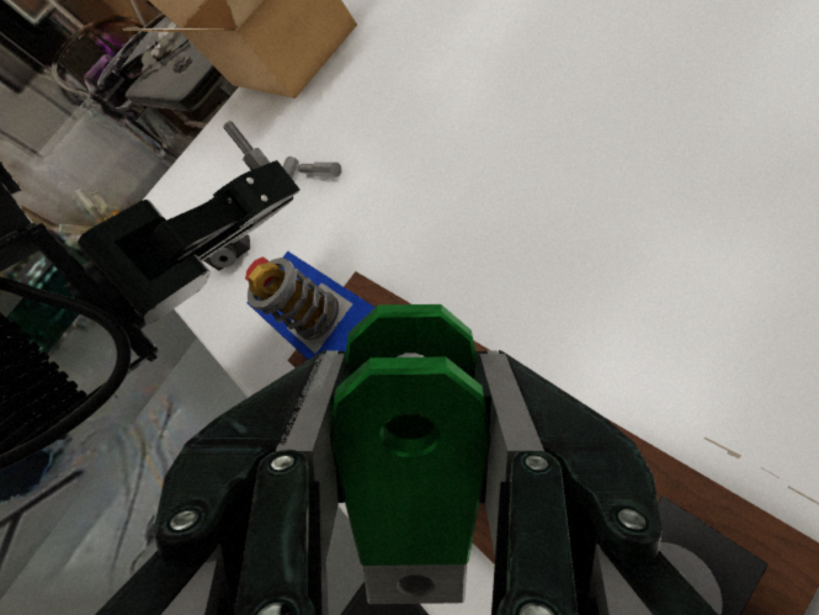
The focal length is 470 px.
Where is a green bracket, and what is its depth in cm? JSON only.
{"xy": [426, 413], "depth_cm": 8.8}
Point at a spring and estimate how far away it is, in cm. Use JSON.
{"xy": [307, 334], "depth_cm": 26.0}
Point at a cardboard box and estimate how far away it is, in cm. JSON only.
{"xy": [272, 49], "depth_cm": 56.9}
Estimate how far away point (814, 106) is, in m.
0.261
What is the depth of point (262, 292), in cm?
23.4
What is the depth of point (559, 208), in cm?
31.3
